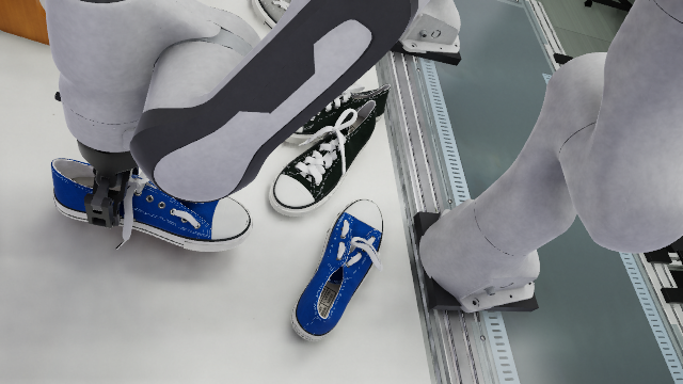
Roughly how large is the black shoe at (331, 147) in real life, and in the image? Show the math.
Real size ~ 24.2 cm
Edge pixels: (283, 214), (365, 102)
Apparent size = sqrt((365 - 283)**2 + (214 - 102)**2) = 139 px
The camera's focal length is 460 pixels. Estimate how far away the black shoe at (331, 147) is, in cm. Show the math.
Distance = focal length * real size / apparent size = 460 * 24.2 / 139 = 80.1 cm
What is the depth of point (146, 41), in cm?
36.8
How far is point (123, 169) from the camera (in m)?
0.498
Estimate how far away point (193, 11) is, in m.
0.377
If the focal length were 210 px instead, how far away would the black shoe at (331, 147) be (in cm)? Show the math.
Distance = focal length * real size / apparent size = 210 * 24.2 / 139 = 36.6 cm
